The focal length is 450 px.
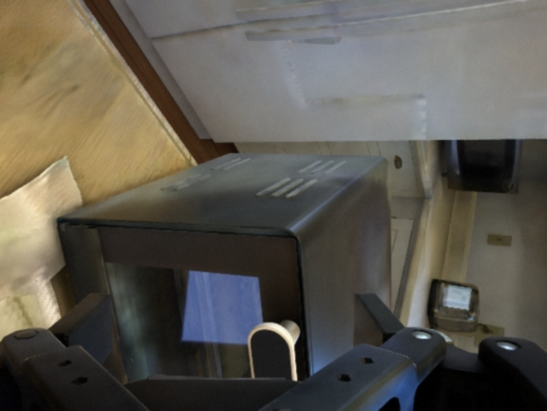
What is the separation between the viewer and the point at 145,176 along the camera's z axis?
43.0cm

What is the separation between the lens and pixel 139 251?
305 millimetres

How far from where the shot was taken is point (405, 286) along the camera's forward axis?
65.88 inches

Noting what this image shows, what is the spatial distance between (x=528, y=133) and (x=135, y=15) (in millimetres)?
1278

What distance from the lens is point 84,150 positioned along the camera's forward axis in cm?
36.5

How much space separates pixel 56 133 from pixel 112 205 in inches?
2.82

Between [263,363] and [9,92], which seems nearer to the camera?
[263,363]

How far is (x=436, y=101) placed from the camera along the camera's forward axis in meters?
1.359

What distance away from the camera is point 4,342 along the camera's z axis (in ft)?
0.353

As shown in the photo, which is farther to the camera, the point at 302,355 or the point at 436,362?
the point at 302,355

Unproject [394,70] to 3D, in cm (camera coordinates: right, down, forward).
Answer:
(35.1, -39.1, 131.8)

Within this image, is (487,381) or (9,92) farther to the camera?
(9,92)

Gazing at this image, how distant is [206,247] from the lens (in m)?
0.284

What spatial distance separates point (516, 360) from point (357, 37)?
50.48 inches

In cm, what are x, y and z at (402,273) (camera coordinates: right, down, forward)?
(49.7, 26.3, 175.8)

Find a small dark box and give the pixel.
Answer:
(457, 311)

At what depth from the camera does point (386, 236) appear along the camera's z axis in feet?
1.416

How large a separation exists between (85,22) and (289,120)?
130.3 cm
